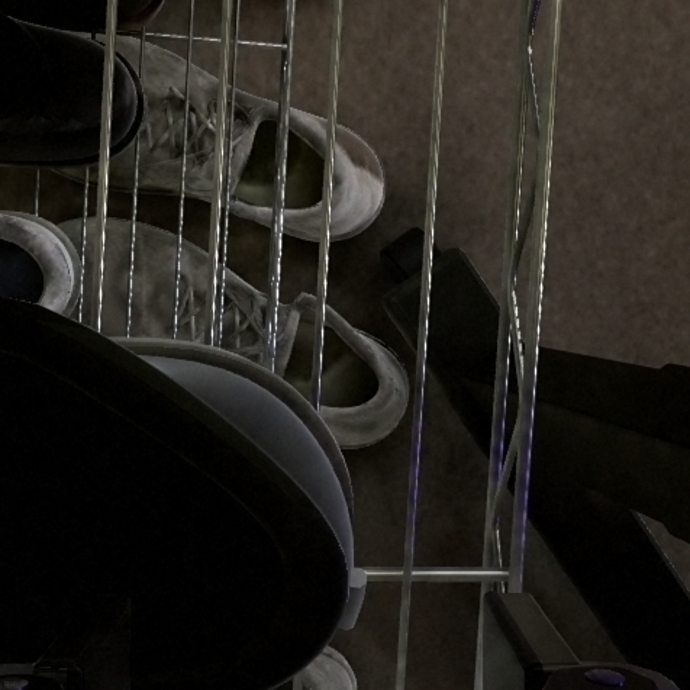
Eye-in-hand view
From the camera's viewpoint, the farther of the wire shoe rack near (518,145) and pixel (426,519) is pixel (426,519).
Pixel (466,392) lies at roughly 86 centimeters from the camera.
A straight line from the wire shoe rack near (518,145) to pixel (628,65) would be 66 centimeters long.
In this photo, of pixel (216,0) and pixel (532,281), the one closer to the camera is pixel (532,281).
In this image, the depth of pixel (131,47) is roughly 80 centimeters.
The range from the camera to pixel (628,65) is 95 centimeters.
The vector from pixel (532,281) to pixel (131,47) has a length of 56 centimeters.
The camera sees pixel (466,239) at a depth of 92 centimeters.
